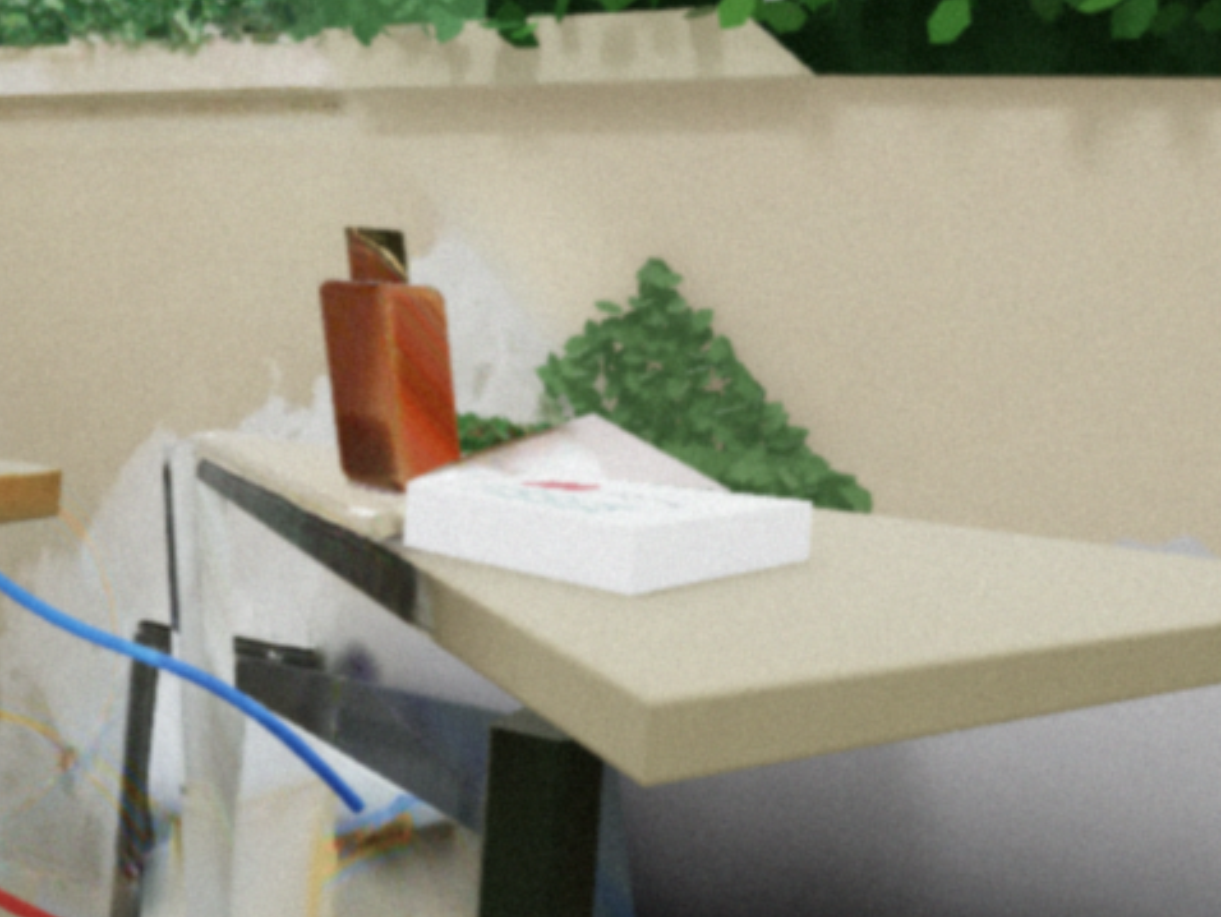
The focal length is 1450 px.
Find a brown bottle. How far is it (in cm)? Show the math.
Location: (402, 371)
Opposite edges: (329, 379), (451, 365)
Apparent size = √((451 − 329)² + (379 − 365)²) = 123 px
Physical size ≈ 4.9 cm
Distance = focal length × physical size / apparent size = 1450 × 4.9 / 123 = 57.8 cm
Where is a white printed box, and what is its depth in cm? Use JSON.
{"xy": [609, 524], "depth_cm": 40.5}
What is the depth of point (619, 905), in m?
0.731
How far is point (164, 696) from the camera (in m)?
0.799
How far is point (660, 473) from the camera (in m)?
0.501
